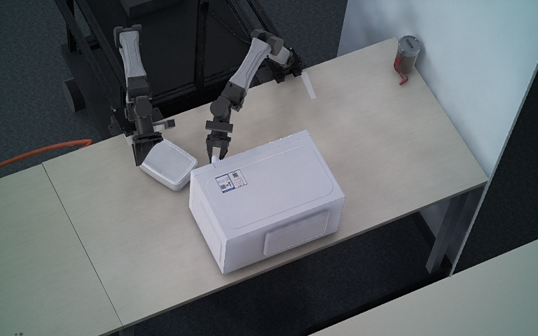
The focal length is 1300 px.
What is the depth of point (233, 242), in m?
4.229
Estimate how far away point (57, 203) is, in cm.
451.5
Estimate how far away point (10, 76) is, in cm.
569.9
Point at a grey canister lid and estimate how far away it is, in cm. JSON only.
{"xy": [406, 47], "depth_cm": 482.0}
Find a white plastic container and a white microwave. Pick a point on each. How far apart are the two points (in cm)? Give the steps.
White plastic container: at (168, 183), depth ~ 455.3 cm
White microwave: at (290, 211), depth ~ 427.1 cm
Offset in the image plane ~ 43.0 cm
Depth offset = 455.3 - 427.1 = 28.2 cm
Straight-line distance = sqrt(offset in the image plane**2 + depth offset**2) = sqrt(43.0**2 + 28.2**2) = 51.4 cm
